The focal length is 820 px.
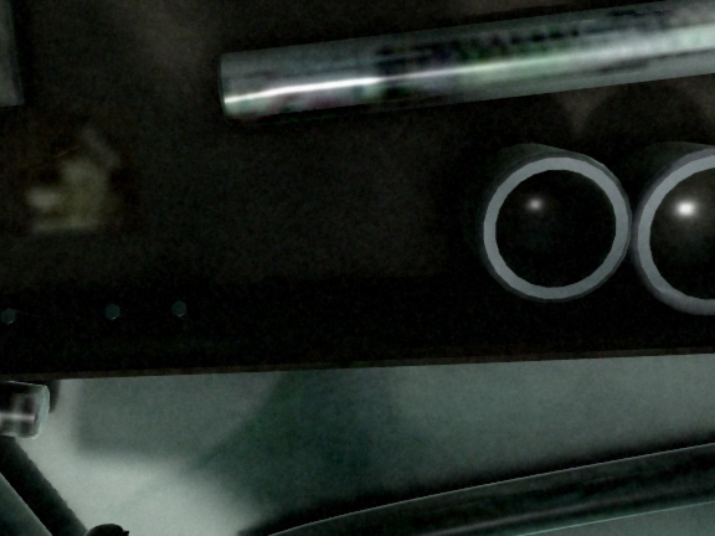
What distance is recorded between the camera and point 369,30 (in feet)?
0.51

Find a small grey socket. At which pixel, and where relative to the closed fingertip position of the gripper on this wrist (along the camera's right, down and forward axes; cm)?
(505, 209), offset (3.4, -4.6, 5.0)

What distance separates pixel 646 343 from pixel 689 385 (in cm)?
5.7

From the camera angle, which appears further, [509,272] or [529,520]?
[529,520]

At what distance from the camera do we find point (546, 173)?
0.470ft

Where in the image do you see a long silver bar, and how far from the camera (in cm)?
(247, 92), 14.5 cm

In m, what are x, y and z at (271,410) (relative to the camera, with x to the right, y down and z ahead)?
(-0.018, 0.030, 0.175)

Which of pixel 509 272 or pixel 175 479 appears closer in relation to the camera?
pixel 509 272

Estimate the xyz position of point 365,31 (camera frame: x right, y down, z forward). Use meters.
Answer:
(0.002, -0.045, 0.156)

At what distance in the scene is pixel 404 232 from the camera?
0.16 meters

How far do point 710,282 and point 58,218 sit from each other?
0.12m

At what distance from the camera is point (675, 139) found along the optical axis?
16.1 centimetres

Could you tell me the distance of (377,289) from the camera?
0.539ft

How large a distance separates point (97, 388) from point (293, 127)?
0.230ft

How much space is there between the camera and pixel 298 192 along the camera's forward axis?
0.16m

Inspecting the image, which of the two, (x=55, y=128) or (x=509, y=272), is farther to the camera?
(x=55, y=128)

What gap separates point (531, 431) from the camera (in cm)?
17.7

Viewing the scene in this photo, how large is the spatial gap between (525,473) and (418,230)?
0.193ft

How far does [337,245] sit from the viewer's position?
0.16 metres
